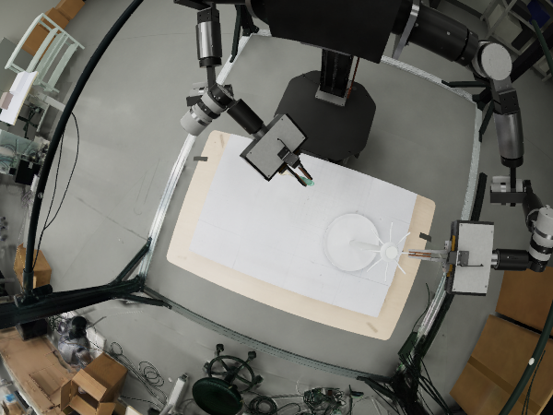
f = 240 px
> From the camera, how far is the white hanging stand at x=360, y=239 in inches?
32.2 inches.
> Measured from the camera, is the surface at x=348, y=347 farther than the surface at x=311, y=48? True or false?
False.
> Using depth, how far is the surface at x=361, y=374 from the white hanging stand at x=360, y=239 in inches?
46.2 inches.
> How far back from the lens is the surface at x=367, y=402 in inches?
50.1 inches.
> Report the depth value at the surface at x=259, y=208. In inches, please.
34.9 inches.
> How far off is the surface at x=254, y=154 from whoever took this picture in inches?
20.1 inches.
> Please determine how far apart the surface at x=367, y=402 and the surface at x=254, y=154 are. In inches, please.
73.9 inches.
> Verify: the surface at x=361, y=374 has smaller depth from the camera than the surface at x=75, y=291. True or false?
False.
